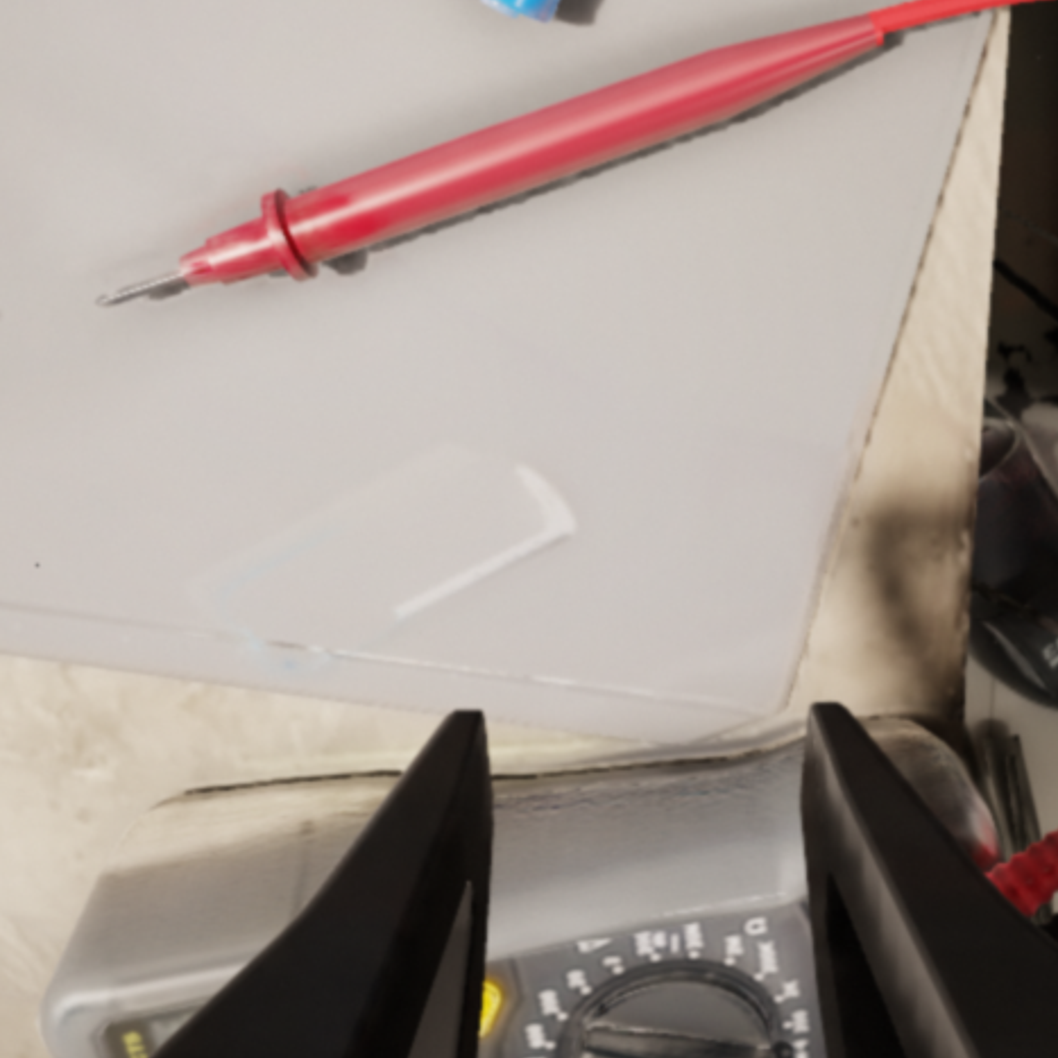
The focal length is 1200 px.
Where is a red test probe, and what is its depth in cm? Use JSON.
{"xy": [481, 164], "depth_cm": 16.4}
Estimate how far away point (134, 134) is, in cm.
17.1
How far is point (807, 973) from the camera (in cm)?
19.1
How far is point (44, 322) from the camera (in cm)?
18.0
